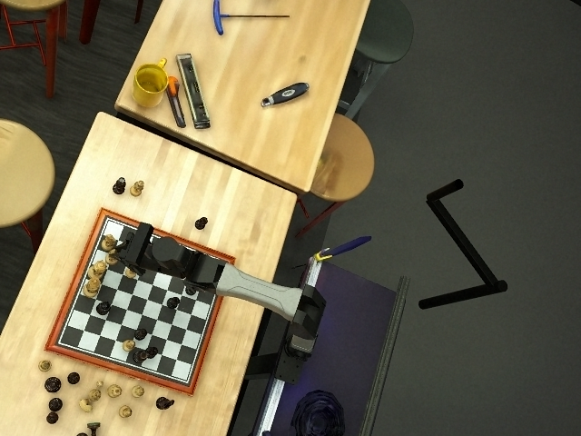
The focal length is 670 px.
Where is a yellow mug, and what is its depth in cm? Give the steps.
Position in the image: (150, 86)
Edges: (150, 63), (150, 106)
Apparent span = 106 - 63 = 43 px
Physical span ~ 11.6 cm
Distance from the camera = focal length * physical span / apparent span = 670 * 11.6 / 43 = 180.7 cm
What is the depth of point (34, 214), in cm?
195.7
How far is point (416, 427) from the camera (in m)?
2.936
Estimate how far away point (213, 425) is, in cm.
168.2
